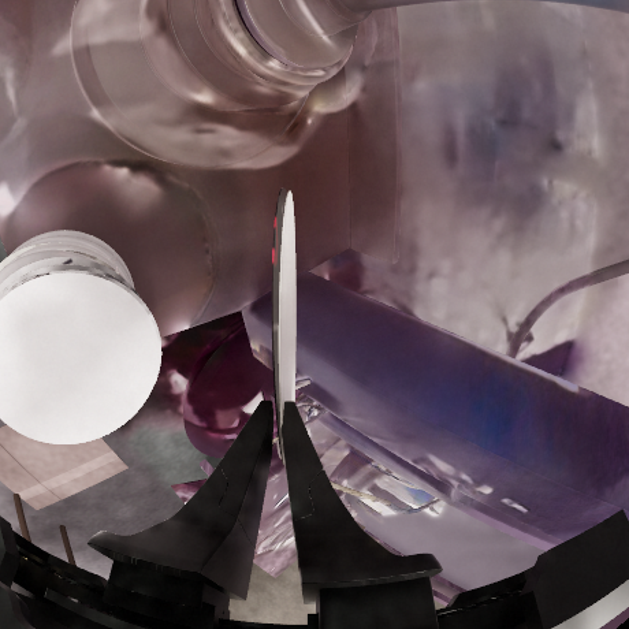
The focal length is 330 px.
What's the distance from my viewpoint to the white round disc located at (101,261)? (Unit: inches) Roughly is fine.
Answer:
8
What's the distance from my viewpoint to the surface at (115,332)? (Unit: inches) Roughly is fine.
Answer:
8
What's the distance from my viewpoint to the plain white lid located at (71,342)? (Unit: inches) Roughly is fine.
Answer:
7
